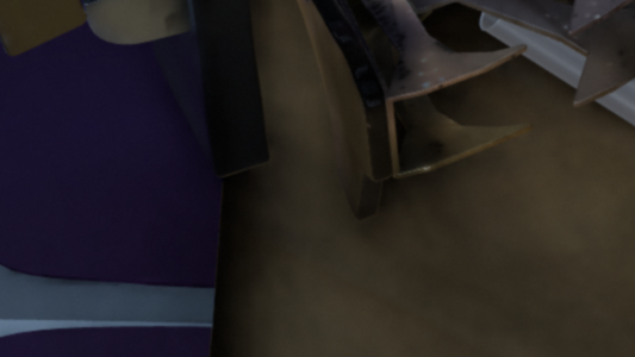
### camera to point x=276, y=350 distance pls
about 51.7 cm

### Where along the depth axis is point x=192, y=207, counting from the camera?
about 52.2 cm

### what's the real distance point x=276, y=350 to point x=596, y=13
about 5.4 cm

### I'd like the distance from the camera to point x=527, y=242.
about 52.5 cm

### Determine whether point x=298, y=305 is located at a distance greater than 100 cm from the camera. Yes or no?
no

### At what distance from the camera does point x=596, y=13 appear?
about 51.1 cm

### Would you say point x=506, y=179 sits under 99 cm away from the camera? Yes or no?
yes

